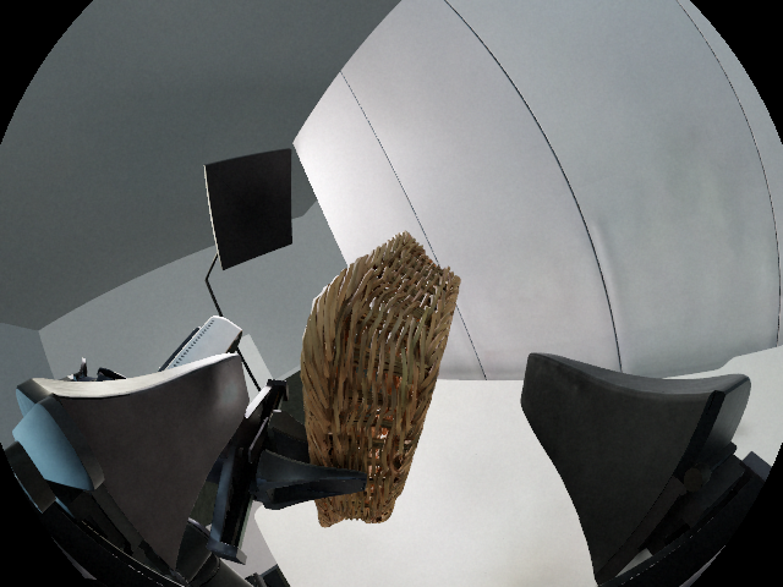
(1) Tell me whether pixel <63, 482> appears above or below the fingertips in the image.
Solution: Pixel <63, 482> appears below the fingertips in the image.
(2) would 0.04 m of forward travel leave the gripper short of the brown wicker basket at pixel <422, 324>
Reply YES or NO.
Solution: YES
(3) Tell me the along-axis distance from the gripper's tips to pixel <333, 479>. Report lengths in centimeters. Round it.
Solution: 5 cm or so.
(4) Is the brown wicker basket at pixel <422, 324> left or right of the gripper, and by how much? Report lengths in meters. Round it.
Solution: Looks like 0.02 m to the right.
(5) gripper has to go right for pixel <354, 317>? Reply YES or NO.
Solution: NO
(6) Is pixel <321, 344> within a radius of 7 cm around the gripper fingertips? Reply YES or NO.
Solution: YES
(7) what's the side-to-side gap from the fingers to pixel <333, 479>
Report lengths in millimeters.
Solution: 35 mm to the left, approximately.
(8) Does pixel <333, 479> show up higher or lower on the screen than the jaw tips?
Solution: Pixel <333, 479> is lower in the image.
